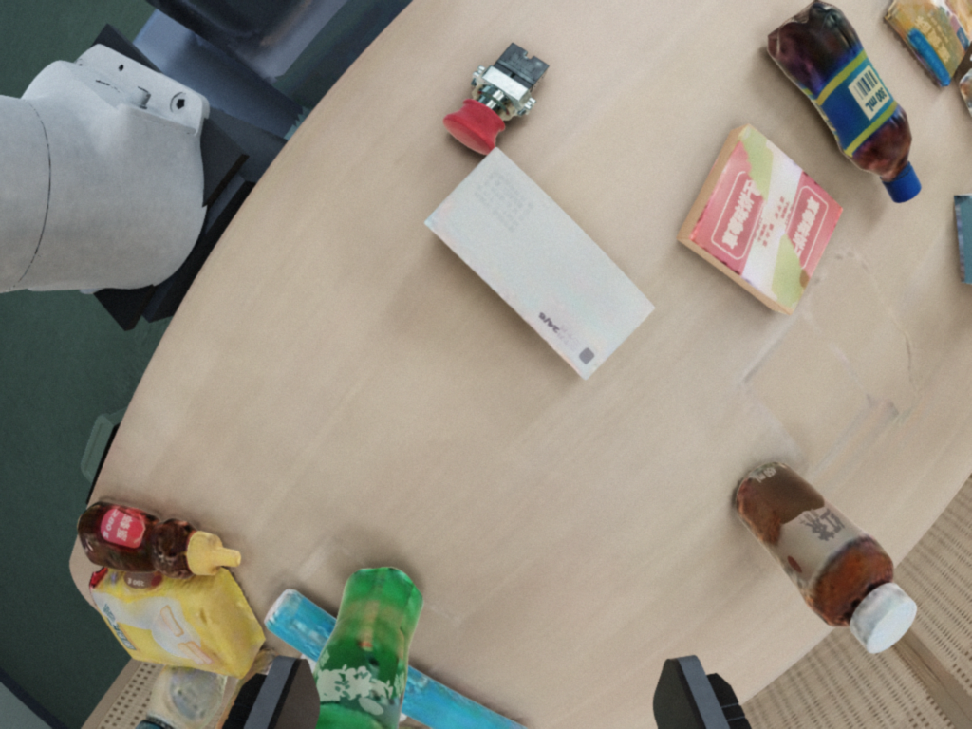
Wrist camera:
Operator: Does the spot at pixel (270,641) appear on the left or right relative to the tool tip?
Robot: Left
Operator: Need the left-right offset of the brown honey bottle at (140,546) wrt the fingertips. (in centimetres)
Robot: Left by 29.1 cm
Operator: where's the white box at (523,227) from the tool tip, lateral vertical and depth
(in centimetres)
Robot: Right by 2.0 cm, up by 10.8 cm, forward by 18.6 cm
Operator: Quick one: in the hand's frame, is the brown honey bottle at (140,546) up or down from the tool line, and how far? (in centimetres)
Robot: Down by 12.9 cm
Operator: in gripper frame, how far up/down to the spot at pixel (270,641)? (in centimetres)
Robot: Down by 26.5 cm
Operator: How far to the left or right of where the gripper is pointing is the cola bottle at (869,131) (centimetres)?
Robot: Right by 26.0 cm
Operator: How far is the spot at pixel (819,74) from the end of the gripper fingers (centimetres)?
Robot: ~37.2 cm
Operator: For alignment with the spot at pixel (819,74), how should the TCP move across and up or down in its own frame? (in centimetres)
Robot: Right by 22.0 cm, up by 22.7 cm
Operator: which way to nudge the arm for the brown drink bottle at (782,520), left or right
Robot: Right
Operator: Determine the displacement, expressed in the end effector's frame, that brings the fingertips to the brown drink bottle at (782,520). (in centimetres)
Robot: Right by 20.5 cm, down by 7.6 cm, forward by 17.3 cm
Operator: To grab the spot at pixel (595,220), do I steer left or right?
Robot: Right
